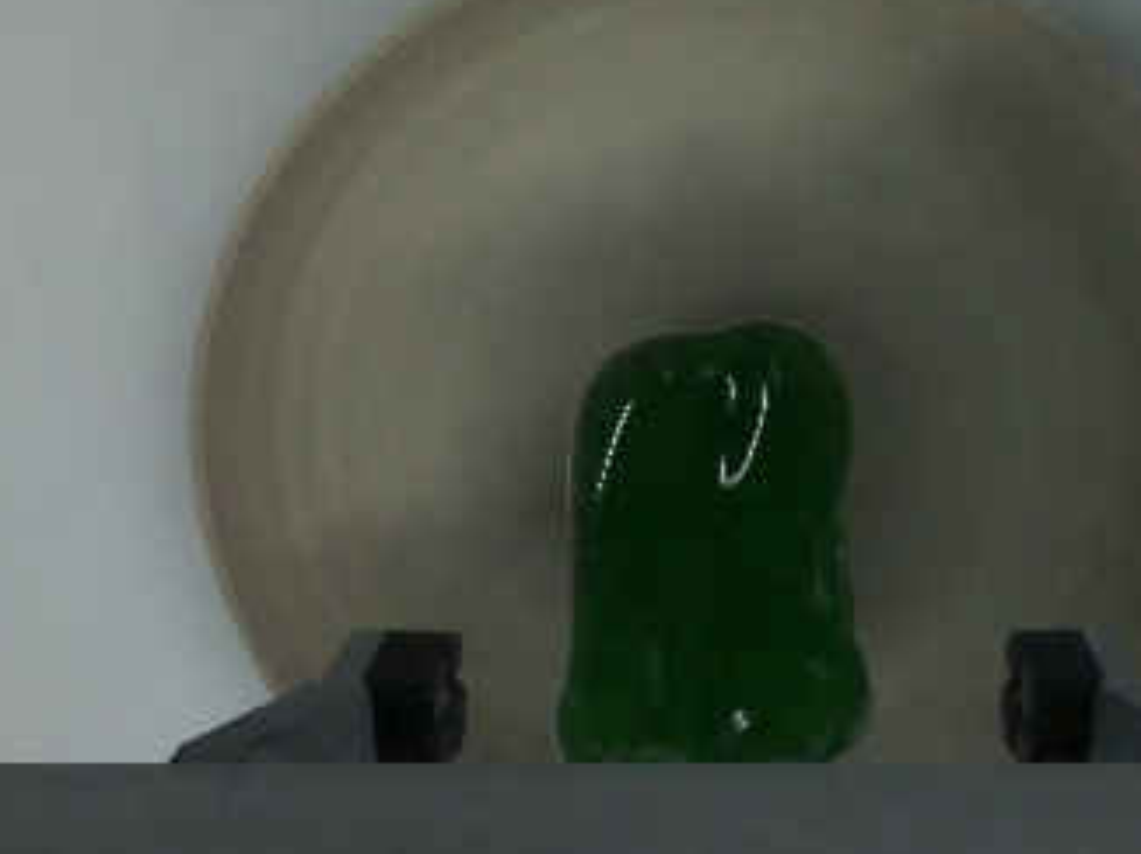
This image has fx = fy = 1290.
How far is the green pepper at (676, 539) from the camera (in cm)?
24.9
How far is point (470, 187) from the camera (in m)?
0.273
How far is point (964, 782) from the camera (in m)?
0.129
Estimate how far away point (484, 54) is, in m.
0.258
